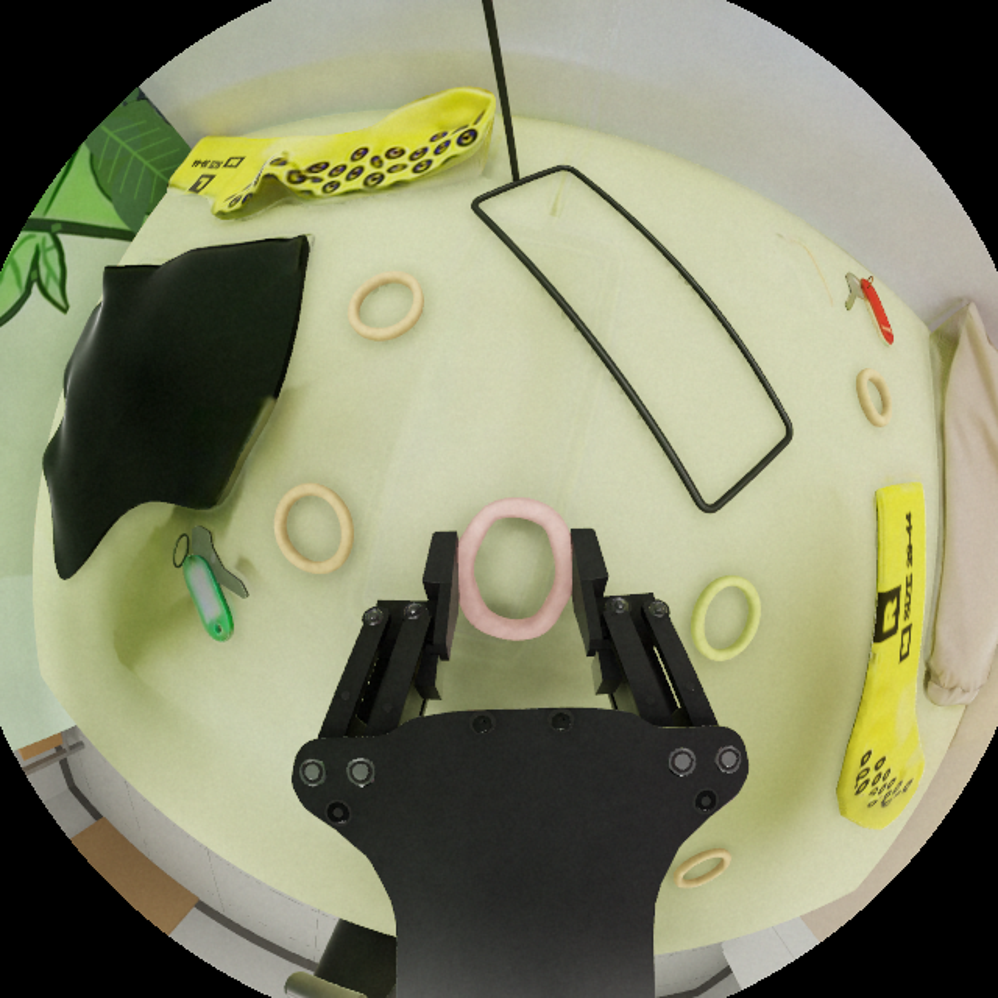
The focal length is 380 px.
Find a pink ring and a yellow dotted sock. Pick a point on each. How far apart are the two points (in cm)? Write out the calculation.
Pink ring: pixel (563, 576), depth: about 10.8 cm
Yellow dotted sock: pixel (437, 141), depth: about 15.6 cm
Offset in the image plane: about 24.9 cm
Depth offset = 15.6 - 10.8 = 4.8 cm
Total distance = sqrt(offset in the image plane^2 + depth offset^2) = sqrt(24.9^2 + 4.8^2) = 25.4 cm
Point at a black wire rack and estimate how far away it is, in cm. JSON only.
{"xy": [702, 507], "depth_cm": 14.7}
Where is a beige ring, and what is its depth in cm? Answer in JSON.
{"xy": [418, 304], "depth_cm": 15.3}
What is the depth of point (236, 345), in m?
0.146
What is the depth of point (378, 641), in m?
0.082
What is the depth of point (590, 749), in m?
0.058
